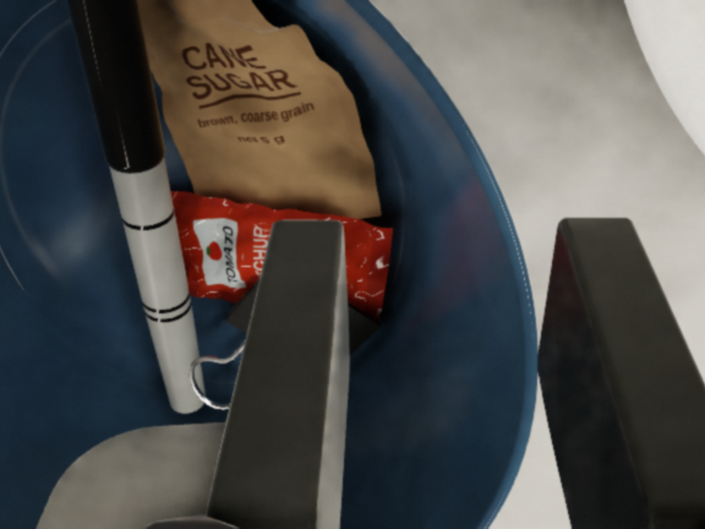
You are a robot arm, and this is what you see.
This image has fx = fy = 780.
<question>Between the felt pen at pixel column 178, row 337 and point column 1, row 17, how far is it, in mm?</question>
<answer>85 mm</answer>
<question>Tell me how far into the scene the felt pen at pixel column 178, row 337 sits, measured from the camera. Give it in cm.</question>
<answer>20.1 cm</answer>
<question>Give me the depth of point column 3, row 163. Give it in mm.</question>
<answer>207 mm</answer>
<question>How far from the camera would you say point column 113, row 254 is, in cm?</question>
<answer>21.4 cm</answer>
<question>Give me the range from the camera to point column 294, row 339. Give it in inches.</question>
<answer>2.5 in</answer>
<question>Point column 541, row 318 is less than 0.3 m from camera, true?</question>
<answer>Yep</answer>
